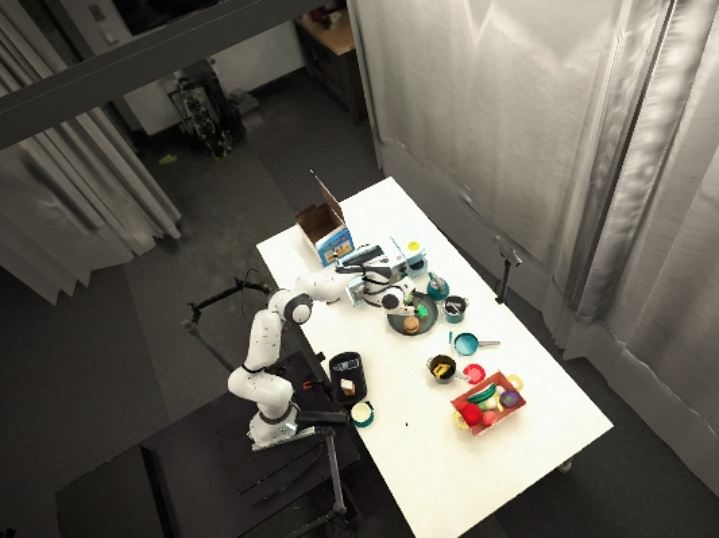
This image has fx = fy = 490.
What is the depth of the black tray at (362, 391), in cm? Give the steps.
True span ≈ 25.7 cm
Edge pixels: (343, 352), (352, 404)
Span in the image = sqrt((352 - 343)^2 + (404 - 352)^2) = 53 px
Distance = focal length * true span / span in the image = 490 * 25.7 / 53 = 237.6 cm
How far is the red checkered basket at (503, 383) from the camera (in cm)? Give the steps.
True span ≈ 33.3 cm
Edge pixels: (455, 424), (521, 381)
Span in the image = sqrt((521 - 455)^2 + (424 - 381)^2) = 79 px
Distance = focal length * true span / span in the image = 490 * 33.3 / 79 = 206.5 cm
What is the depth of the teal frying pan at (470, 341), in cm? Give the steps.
True span ≈ 20.9 cm
Edge pixels: (454, 344), (500, 344)
Span in the image = 500 - 454 = 46 px
Distance = focal length * true span / span in the image = 490 * 20.9 / 46 = 222.6 cm
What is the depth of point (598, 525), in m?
2.470
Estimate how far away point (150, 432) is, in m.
3.092
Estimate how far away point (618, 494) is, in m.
2.537
